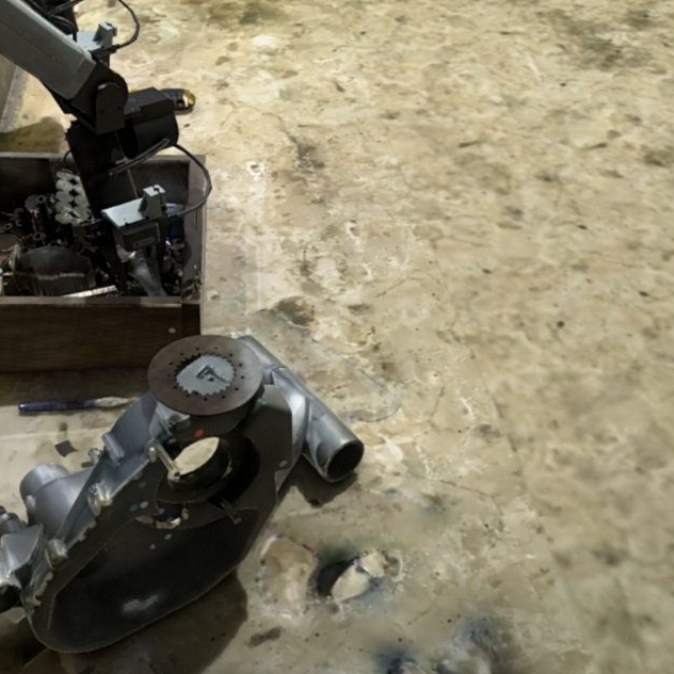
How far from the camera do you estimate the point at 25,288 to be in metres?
1.22

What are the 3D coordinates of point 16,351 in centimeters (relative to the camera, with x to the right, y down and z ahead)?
(-37.5, 1.7, 113.5)

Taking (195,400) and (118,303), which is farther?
(118,303)

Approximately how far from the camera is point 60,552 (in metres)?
0.80

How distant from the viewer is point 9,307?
1088mm

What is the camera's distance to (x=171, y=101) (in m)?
1.15

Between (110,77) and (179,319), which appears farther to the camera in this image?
(179,319)

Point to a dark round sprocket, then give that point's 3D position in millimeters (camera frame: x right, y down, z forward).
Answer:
[174,351], at (-142, 13, 848)

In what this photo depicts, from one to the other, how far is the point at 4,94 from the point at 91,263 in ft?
1.65

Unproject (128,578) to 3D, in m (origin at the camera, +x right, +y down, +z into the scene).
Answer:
(-0.201, 0.233, 0.934)

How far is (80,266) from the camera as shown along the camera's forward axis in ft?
3.98

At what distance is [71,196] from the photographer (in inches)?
50.15

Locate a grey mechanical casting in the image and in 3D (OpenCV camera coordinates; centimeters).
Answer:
[150,547], at (-18.0, 20.3, 93.4)

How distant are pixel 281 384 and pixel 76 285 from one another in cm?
32.3

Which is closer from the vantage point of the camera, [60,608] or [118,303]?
[60,608]

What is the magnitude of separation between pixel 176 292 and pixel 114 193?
17.6cm

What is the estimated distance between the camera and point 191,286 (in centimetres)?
112.1

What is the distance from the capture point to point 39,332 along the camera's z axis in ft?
3.67

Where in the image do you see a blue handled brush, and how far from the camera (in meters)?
[83, 405], 1.117 meters

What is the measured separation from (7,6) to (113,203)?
0.25m
